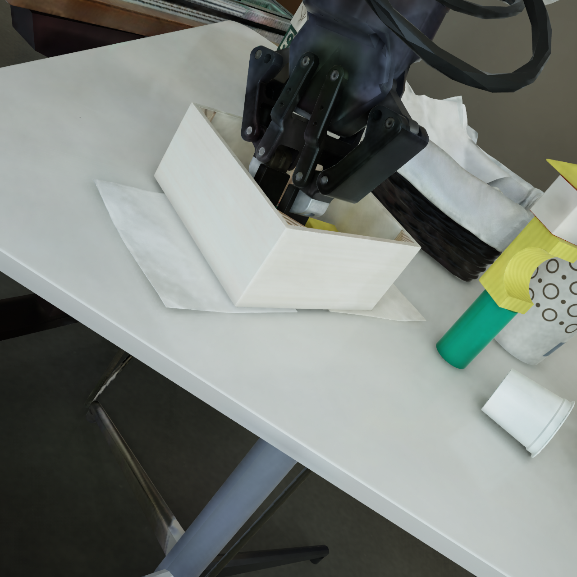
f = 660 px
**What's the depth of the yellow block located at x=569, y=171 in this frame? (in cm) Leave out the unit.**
43.3

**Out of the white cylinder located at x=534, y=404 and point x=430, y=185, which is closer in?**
white cylinder located at x=534, y=404

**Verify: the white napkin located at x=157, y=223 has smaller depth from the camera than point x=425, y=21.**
No

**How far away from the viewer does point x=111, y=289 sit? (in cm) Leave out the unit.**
34.6

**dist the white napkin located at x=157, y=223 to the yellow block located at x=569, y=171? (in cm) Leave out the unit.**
27.2

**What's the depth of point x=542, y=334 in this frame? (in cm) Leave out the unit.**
54.9

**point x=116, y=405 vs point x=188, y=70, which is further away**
point x=116, y=405

